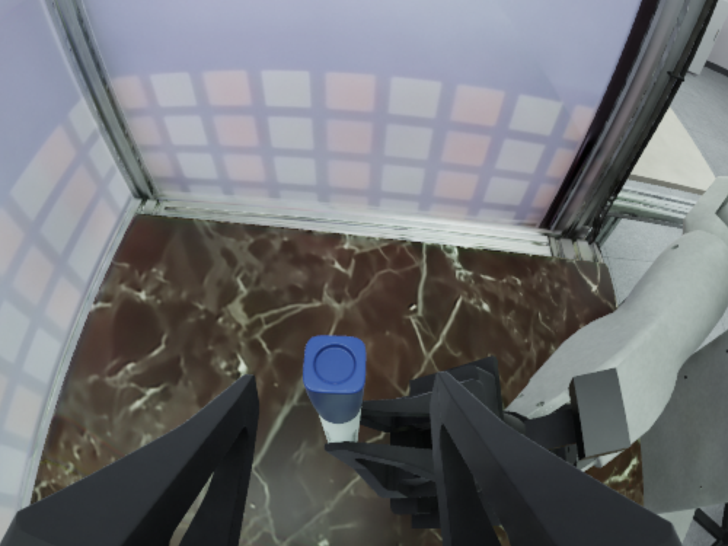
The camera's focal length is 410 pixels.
### ok so the point at (498, 424) and the blue marker cap at (337, 374), which one is further away from the camera in this shot
blue marker cap at (337, 374)

### ok so the point at (626, 268) and the point at (171, 388), which one is further away from the camera in this shot
point at (626, 268)

### What is the depth value of the point at (120, 388) (inches)? A rough figure will do.
16

